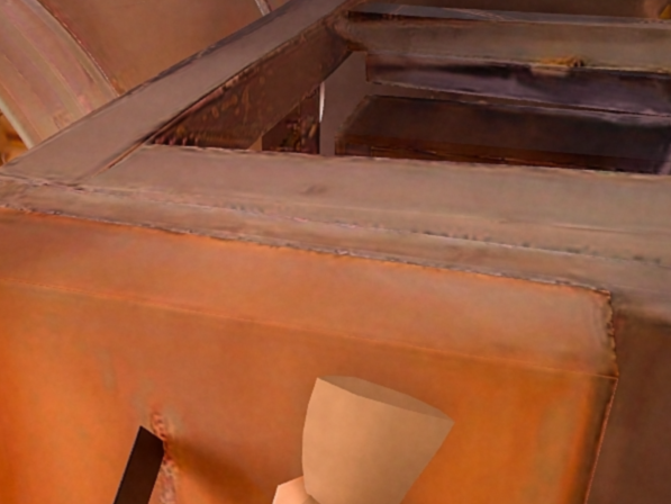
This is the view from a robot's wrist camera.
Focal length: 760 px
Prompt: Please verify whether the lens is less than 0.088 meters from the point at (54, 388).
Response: No.

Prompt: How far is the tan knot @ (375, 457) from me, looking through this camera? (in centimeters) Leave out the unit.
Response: 11

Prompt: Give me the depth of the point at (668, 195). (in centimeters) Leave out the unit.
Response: 16

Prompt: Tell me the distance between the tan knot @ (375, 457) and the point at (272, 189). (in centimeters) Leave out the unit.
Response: 9

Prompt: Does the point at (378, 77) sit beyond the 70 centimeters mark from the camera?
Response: No.

